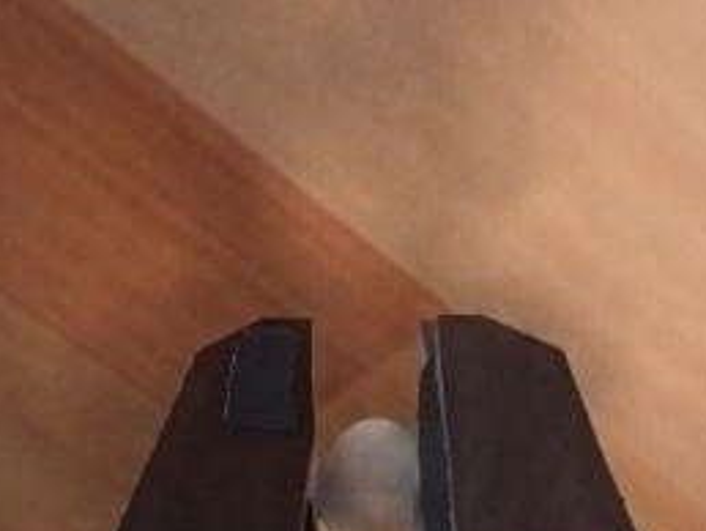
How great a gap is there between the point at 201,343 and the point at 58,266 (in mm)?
16

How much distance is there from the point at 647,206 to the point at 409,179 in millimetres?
22

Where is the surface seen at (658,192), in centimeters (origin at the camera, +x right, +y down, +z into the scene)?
(2.8, -0.7, 15.3)

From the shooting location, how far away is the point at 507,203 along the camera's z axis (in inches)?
6.07

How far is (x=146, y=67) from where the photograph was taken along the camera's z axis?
0.146 metres

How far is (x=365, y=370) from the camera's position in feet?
0.550

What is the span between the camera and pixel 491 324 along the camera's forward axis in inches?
5.51

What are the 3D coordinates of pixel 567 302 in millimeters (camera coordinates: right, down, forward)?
(21, 4, 161)

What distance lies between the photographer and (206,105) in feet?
0.486

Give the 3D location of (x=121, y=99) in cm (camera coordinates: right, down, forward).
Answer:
(-2.0, -1.5, 14.8)

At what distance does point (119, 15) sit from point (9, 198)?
0.075 feet

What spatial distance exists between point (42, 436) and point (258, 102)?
4.8 centimetres

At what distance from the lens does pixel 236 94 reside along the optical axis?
14.7cm

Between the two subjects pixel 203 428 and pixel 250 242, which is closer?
pixel 203 428

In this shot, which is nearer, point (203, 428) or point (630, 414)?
point (203, 428)

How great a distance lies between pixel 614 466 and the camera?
0.175m

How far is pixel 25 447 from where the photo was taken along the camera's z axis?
175mm

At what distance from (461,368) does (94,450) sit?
55 millimetres

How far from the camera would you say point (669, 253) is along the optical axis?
158 millimetres
